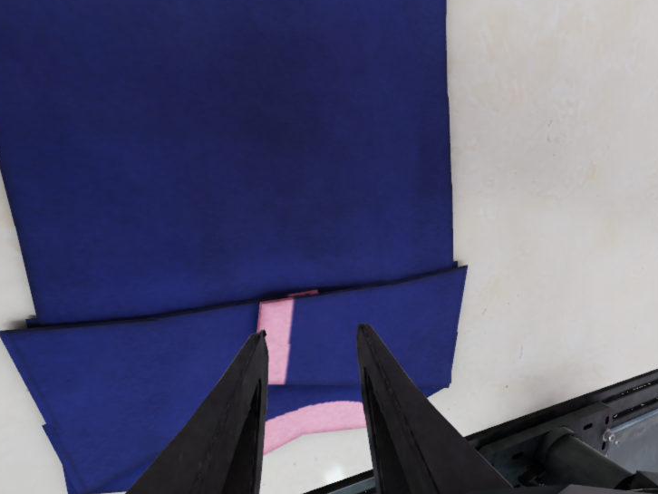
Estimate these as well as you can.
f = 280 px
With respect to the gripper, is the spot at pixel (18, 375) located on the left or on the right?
left
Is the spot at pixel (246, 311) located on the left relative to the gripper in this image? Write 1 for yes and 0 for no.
1
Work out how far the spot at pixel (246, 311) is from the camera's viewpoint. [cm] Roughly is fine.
19 cm
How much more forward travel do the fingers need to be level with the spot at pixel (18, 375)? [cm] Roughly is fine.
3 cm
